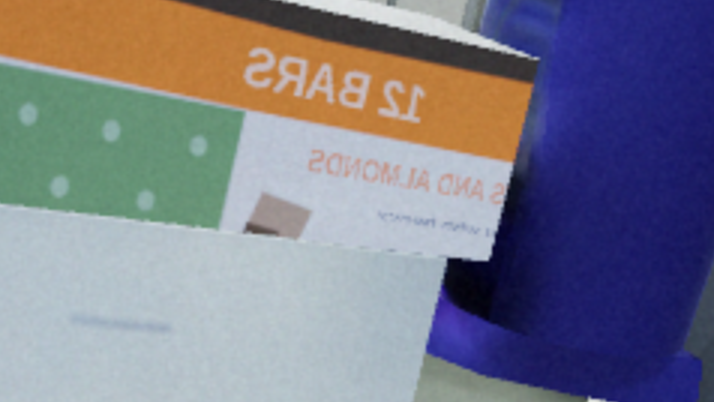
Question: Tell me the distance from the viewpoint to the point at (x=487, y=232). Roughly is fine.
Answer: 62 centimetres

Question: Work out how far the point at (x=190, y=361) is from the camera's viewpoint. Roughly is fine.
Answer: 59 centimetres

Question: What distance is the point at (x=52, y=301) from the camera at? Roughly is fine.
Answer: 56 centimetres

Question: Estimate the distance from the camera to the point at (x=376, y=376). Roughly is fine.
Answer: 62 centimetres

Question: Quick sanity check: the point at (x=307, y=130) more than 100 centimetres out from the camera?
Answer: no

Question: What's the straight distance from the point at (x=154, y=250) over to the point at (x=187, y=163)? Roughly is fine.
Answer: 4 centimetres

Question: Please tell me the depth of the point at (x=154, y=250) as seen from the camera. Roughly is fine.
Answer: 57 centimetres

